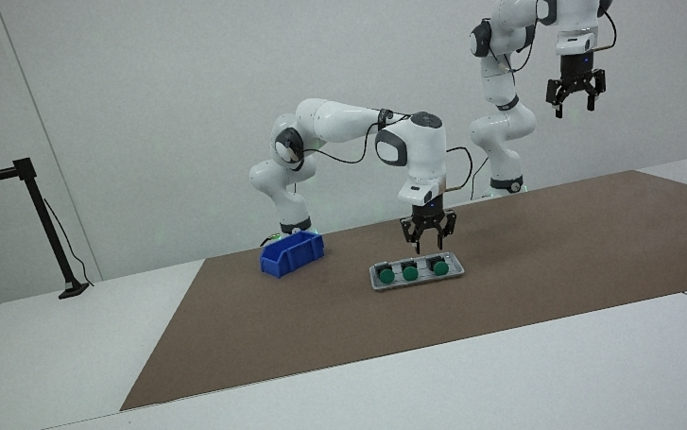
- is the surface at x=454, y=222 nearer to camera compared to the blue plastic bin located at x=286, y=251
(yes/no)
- yes
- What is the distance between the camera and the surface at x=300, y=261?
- It's 138.4 cm away.
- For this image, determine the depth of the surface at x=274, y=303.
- The camera is 118.7 cm from the surface at x=274, y=303.
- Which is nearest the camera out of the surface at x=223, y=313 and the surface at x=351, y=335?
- Closer: the surface at x=351, y=335
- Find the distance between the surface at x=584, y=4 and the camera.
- Depth: 103.9 cm.
